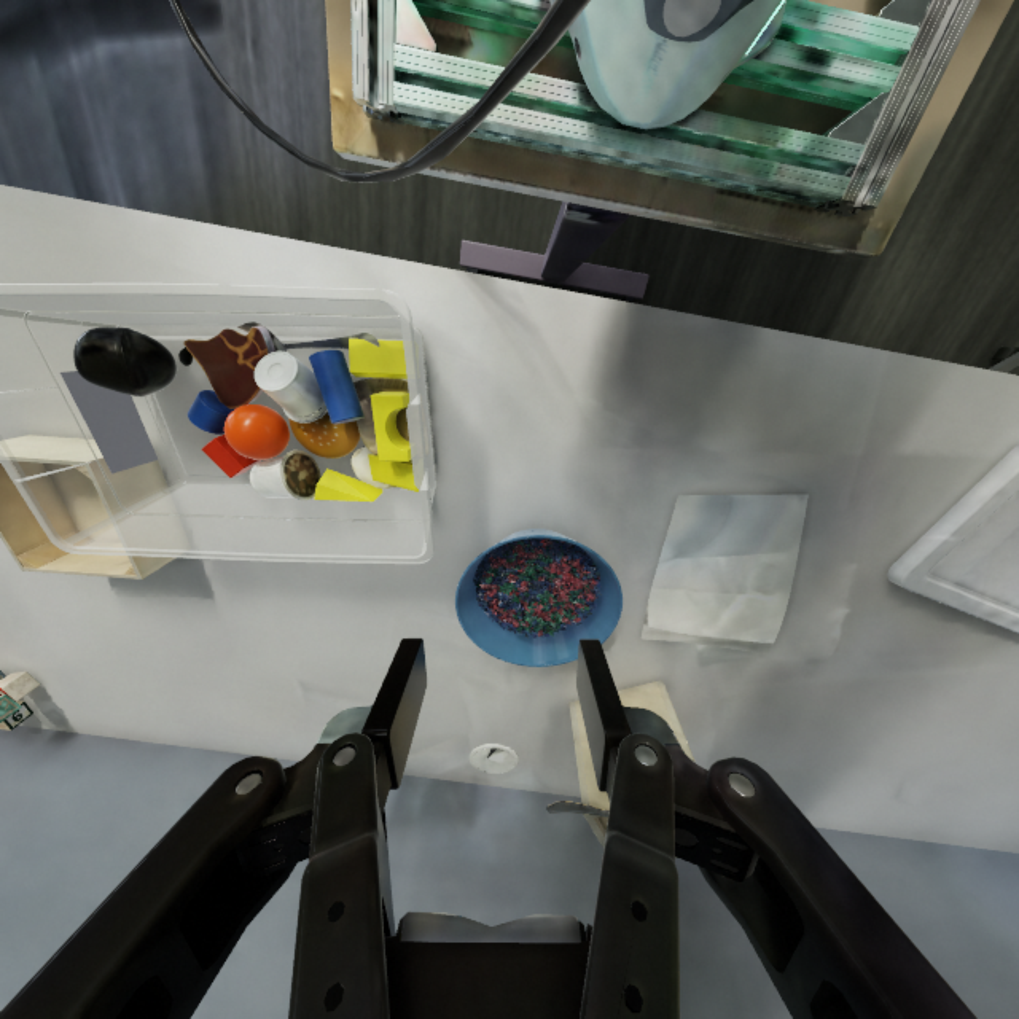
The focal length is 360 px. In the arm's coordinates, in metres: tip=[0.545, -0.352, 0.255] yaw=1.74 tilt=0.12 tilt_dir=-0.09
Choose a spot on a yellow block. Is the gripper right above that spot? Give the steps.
Yellow block: at (384, 411)
Going straight down, the gripper lands at: (514, 448)
Offset right in the image: about -0.114 m
Offset up in the image: about 0.045 m
Image right, in the arm's axes = (cos(yaw), sin(yaw)) = (cos(1.74), sin(1.74)) = (-0.168, 0.986)
Image up, in the arm's axes = (-sin(yaw), cos(yaw)) = (-0.986, -0.168)
Move = offset right * image right + offset up * image up = -0.114 * (-0.168, 0.986) + 0.045 * (-0.986, -0.168) = (-0.025, -0.120) m
Target = tip + move = (0.545, -0.352) + (-0.025, -0.120) = (0.520, -0.472) m
Length of the move = sqrt((-0.025)^2 + (-0.120)^2) = 0.123 m
Lined up (within 0.02 m)? 0.123 >= 0.02, so no
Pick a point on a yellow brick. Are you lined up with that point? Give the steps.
Yellow brick: at (362, 354)
Going straight down, the gripper lands at: (514, 448)
Offset right in the image: about -0.132 m
Offset up in the image: about 0.090 m
Image right, in the arm's axes = (cos(yaw), sin(yaw)) = (cos(1.74), sin(1.74)) = (-0.168, 0.986)
Image up, in the arm's axes = (-sin(yaw), cos(yaw)) = (-0.986, -0.168)
Move = offset right * image right + offset up * image up = -0.132 * (-0.168, 0.986) + 0.090 * (-0.986, -0.168) = (-0.067, -0.145) m
Target = tip + move = (0.545, -0.352) + (-0.067, -0.145) = (0.478, -0.497) m
Length of the move = sqrt((-0.067)^2 + (-0.145)^2) = 0.160 m
Lined up (within 0.02 m)? 0.160 >= 0.02, so no
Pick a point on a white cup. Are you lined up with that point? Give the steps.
White cup: at (303, 397)
Going straight down, the gripper lands at: (514, 448)
Offset right in the image: about -0.179 m
Offset up in the image: about 0.058 m
Image right, in the arm's axes = (cos(yaw), sin(yaw)) = (cos(1.74), sin(1.74)) = (-0.168, 0.986)
Image up, in the arm's axes = (-sin(yaw), cos(yaw)) = (-0.986, -0.168)
Move = offset right * image right + offset up * image up = -0.179 * (-0.168, 0.986) + 0.058 * (-0.986, -0.168) = (-0.027, -0.186) m
Target = tip + move = (0.545, -0.352) + (-0.027, -0.186) = (0.518, -0.538) m
Length of the move = sqrt((-0.027)^2 + (-0.186)^2) = 0.188 m
Lined up (within 0.02 m)? 0.188 >= 0.02, so no
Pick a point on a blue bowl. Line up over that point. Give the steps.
Blue bowl: at (535, 652)
Going straight down, the gripper lands at: (514, 448)
Offset right in the image: about 0.028 m
Offset up in the image: about -0.232 m
Image right, in the arm's axes = (cos(yaw), sin(yaw)) = (cos(1.74), sin(1.74)) = (-0.168, 0.986)
Image up, in the arm's axes = (-sin(yaw), cos(yaw)) = (-0.986, -0.168)
Move = offset right * image right + offset up * image up = 0.028 * (-0.168, 0.986) + (-0.232) * (-0.986, -0.168) = (0.224, 0.067) m
Target = tip + move = (0.545, -0.352) + (0.224, 0.067) = (0.769, -0.285) m
Length of the move = sqrt(0.224^2 + 0.067^2) = 0.234 m
Lined up before moving (within 0.02 m)? 0.234 >= 0.02, so no
